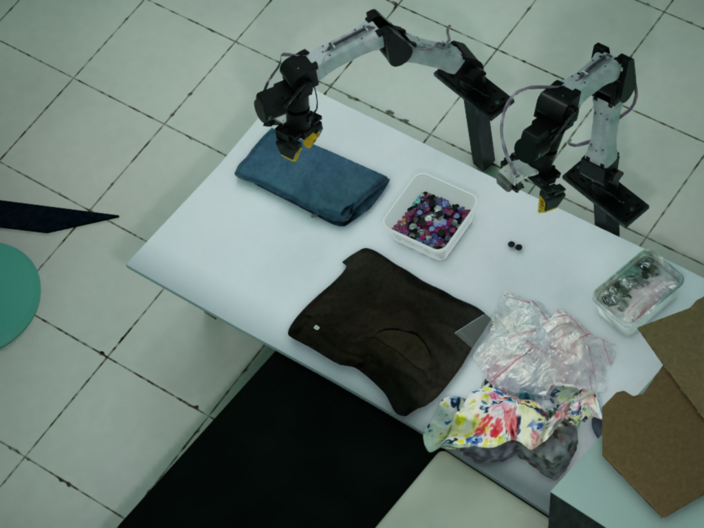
**what is distance of the folded dark brown trousers at pixel (384, 332) to the camera
Round it.**
15 ft

**Can you estimate how far the spot at (342, 389) is from the rectangular clear plastic container at pixel (628, 330)? Round it.**
2 ft

**How far from the camera would you say the spot at (550, 188) is? Round it.**
14 ft

**distance from camera to the folded blue trousers at pixel (350, 195)? Round it.**
15 ft

**what is distance between the folded blue trousers at pixel (350, 195) and the spot at (43, 399)
Round it.**
3 ft

**distance from the spot at (550, 188) to the folded dark brown trousers at pixel (384, 332)? Round it.**
2 ft

